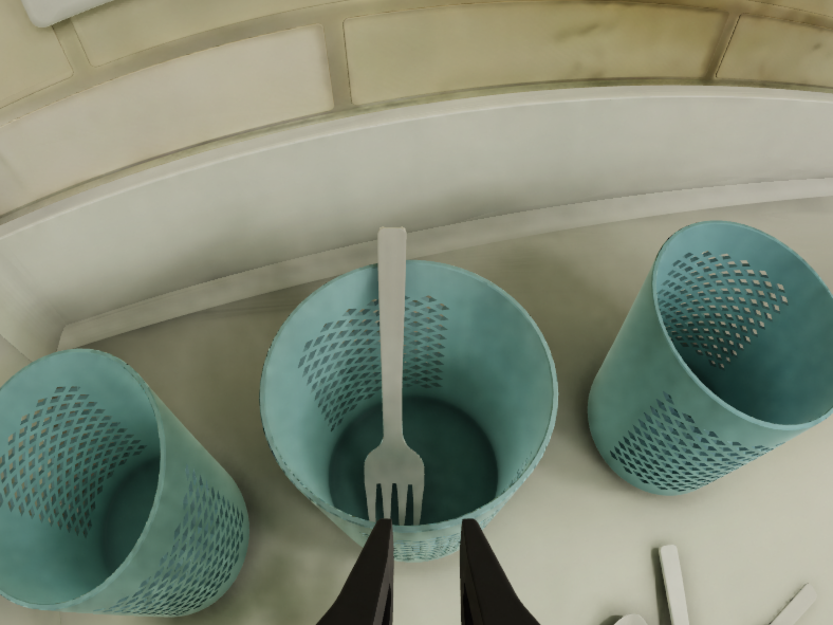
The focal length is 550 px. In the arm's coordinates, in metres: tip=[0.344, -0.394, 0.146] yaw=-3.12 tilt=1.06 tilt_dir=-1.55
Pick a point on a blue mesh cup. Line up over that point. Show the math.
Blue mesh cup: at (159, 501)
Going straight down, the gripper lands at: (424, 579)
Error right in the picture: about -0.080 m
Error up in the picture: about 0.010 m
Picture right, in the arm's axes = (cos(yaw), sin(yaw)) = (cos(-3.12), sin(-3.12)) = (-1.000, -0.022)
Picture up, in the arm's axes = (-sin(yaw), cos(yaw)) = (0.022, -1.000)
Move = error right * picture right + error up * picture up = -0.080 * (-1.000, -0.022) + 0.010 * (0.022, -1.000) = (0.080, -0.008) m
Target = tip + move = (0.344, -0.394) + (0.080, -0.008) = (0.424, -0.402) m
Length of the move = sqrt(0.080^2 + (-0.008)^2) = 0.080 m
Lined up before the move (within 0.02 m)? 0.080 >= 0.02, so no
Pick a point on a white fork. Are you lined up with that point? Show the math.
White fork: at (388, 456)
Going straight down, the gripper lands at: (424, 579)
Error right in the picture: about -0.016 m
Error up in the picture: about 0.048 m
Picture right, in the arm's axes = (cos(yaw), sin(yaw)) = (cos(-3.12), sin(-3.12)) = (-1.000, -0.022)
Picture up, in the arm's axes = (-sin(yaw), cos(yaw)) = (0.022, -1.000)
Move = error right * picture right + error up * picture up = -0.016 * (-1.000, -0.022) + 0.048 * (0.022, -1.000) = (0.017, -0.048) m
Target = tip + move = (0.344, -0.394) + (0.017, -0.048) = (0.361, -0.442) m
Length of the move = sqrt(0.017^2 + (-0.048)^2) = 0.051 m
Lined up (within 0.02 m)? 0.051 >= 0.02, so no
